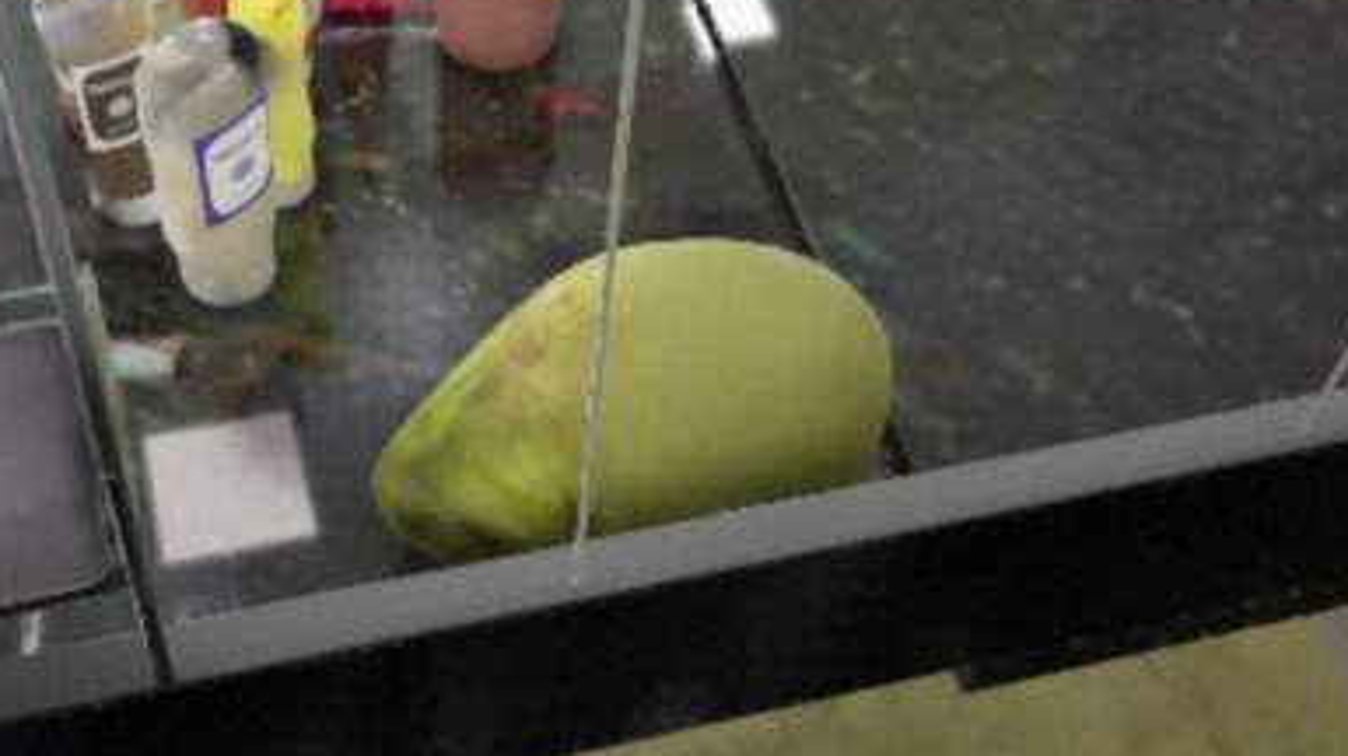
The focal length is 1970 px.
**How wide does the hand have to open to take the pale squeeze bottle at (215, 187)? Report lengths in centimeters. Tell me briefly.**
6.0 centimetres wide.

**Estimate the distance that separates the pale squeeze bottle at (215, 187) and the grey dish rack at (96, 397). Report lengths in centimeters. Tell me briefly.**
approx 35.2 centimetres

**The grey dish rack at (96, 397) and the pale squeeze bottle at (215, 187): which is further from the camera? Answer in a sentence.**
It would be the pale squeeze bottle.

